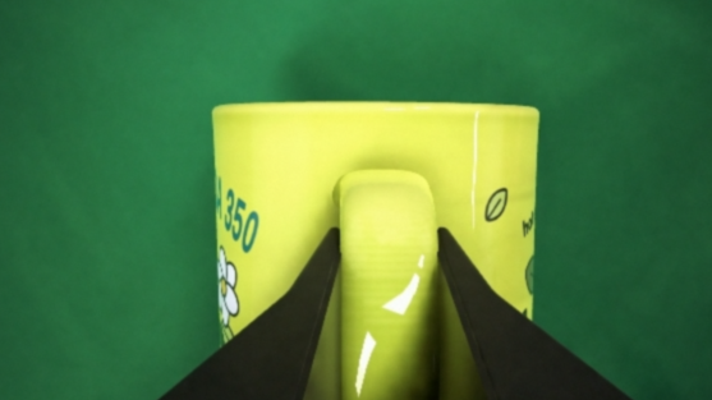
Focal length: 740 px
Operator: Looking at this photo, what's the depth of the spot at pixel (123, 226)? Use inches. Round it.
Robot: Depth: 10 inches.
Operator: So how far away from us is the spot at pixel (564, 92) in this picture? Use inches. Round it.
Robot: 10 inches from the camera.
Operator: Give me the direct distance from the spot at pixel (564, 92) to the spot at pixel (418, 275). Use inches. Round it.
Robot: ~6 inches
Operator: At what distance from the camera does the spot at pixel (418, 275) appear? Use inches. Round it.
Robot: 5 inches from the camera.
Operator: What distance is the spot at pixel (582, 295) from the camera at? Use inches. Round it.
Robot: Around 10 inches.
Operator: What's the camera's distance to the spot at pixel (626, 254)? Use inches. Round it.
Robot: Around 10 inches.
